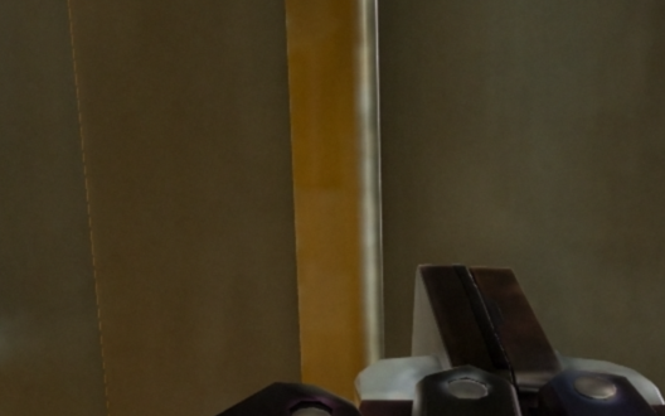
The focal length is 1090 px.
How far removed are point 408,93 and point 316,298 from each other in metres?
0.047

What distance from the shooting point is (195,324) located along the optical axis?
0.962ft

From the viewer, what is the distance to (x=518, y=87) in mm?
207

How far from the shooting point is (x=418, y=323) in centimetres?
16.4

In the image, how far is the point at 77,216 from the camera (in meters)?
0.328

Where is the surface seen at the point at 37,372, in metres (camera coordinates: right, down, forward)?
(-0.101, 0.056, 0.367)

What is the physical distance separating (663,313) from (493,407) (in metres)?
0.086

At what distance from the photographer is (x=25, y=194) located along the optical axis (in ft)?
1.139

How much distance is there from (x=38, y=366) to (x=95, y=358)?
3.8 centimetres

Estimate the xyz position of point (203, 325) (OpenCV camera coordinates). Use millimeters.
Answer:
(-35, 32, 291)

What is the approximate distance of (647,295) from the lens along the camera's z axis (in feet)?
0.646

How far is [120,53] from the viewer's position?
29.2 cm

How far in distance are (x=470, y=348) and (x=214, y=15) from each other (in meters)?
0.146

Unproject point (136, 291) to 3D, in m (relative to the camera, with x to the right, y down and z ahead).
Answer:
(-0.056, 0.024, 0.310)

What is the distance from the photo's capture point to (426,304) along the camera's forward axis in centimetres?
15.7

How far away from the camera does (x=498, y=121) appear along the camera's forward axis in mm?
212
